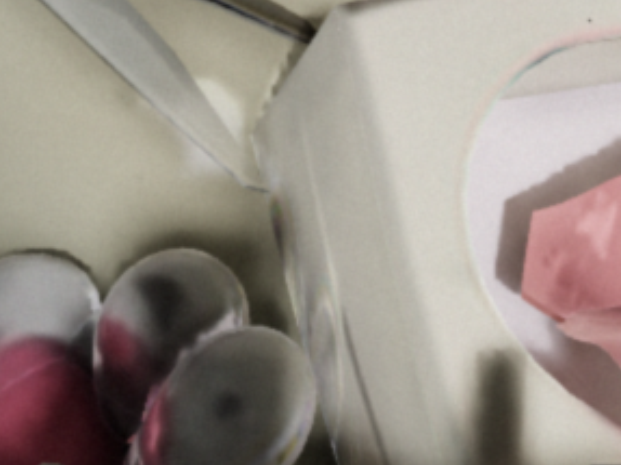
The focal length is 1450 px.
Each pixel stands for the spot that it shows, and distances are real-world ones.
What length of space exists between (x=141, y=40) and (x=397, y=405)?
0.10 m

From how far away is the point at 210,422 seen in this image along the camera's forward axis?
23.5 cm

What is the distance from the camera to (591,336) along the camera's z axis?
0.862ft

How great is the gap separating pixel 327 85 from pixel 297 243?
1.70 inches

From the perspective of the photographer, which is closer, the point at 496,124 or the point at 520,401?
the point at 520,401

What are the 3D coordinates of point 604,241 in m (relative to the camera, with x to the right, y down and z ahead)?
(0.057, 0.002, 0.279)

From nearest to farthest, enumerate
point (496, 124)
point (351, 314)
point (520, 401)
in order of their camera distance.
1. point (520, 401)
2. point (351, 314)
3. point (496, 124)

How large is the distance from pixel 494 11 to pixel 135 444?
9.9cm

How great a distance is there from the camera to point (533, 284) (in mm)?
280

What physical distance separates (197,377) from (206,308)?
18mm

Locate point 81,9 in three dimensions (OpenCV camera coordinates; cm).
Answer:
(-4.7, -4.6, 30.0)

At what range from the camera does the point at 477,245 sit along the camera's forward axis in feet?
1.02

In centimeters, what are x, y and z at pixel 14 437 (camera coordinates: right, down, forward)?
(-5.2, 3.6, 25.9)

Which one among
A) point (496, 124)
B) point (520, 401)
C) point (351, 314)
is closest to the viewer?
point (520, 401)

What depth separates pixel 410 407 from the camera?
0.24 m

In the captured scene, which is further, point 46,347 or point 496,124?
point 496,124

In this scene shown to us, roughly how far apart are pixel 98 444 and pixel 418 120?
83 mm

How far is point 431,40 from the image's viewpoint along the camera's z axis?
0.806ft

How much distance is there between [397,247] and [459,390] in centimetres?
2.5

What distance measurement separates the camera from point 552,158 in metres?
0.32

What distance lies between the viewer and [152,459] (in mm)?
246

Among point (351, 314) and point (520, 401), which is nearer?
point (520, 401)

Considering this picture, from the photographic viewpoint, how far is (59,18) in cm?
30.0
